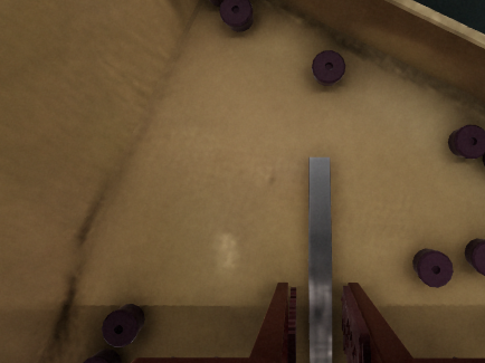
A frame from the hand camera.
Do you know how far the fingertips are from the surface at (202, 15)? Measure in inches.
Roughly 5.0 in
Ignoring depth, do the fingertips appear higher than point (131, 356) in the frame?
Yes
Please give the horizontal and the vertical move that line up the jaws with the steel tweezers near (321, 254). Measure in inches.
0.1 in to the right; 0.8 in up
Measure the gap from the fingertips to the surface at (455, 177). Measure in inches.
Roughly 2.9 in
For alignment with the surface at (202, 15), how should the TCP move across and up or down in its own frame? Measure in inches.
1.9 in to the left; 4.6 in up
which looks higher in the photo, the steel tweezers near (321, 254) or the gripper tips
The steel tweezers near (321, 254)
